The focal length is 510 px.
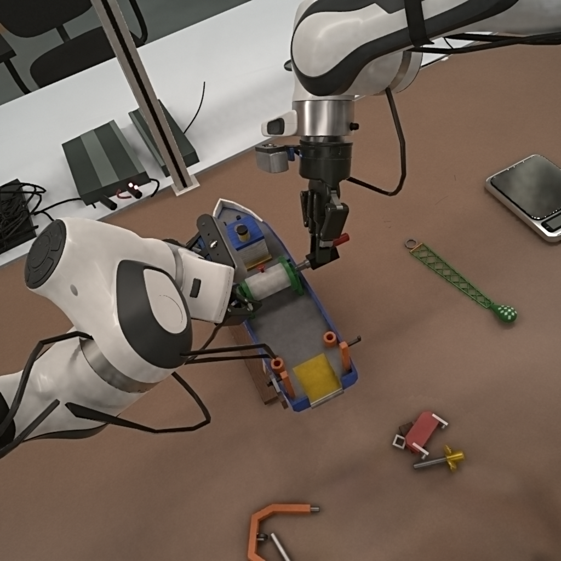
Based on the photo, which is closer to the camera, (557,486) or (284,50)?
(557,486)

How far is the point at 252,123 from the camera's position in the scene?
1388 mm

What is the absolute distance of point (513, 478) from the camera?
77.6cm

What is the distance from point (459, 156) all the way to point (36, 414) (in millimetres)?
1047

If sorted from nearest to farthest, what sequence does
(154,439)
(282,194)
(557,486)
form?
(557,486) → (154,439) → (282,194)

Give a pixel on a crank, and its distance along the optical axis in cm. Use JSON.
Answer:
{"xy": [311, 258], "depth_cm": 77.2}

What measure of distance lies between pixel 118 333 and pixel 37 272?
0.10 m

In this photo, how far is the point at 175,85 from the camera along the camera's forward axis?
5.111 ft

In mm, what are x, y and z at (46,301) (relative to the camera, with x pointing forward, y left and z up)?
(1138, 522, -46)

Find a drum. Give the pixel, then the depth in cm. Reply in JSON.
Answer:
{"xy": [274, 282], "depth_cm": 75.8}

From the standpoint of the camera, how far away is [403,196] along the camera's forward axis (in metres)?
1.14

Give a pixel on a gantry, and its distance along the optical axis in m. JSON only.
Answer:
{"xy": [254, 526], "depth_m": 0.784}

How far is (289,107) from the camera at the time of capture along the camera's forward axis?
140.3 cm

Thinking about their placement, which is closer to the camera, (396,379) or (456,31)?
(456,31)

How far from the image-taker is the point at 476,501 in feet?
2.51

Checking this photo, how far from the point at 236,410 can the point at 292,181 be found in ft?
1.89

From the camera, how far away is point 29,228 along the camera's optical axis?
1.25 m

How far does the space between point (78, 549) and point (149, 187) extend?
830mm

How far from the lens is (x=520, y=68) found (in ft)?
4.36

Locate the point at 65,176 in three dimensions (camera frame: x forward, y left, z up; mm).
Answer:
(1390, 586, 283)

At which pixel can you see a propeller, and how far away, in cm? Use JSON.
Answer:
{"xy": [453, 458], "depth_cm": 78.2}

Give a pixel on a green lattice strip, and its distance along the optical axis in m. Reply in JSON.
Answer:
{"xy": [504, 314], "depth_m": 0.906}
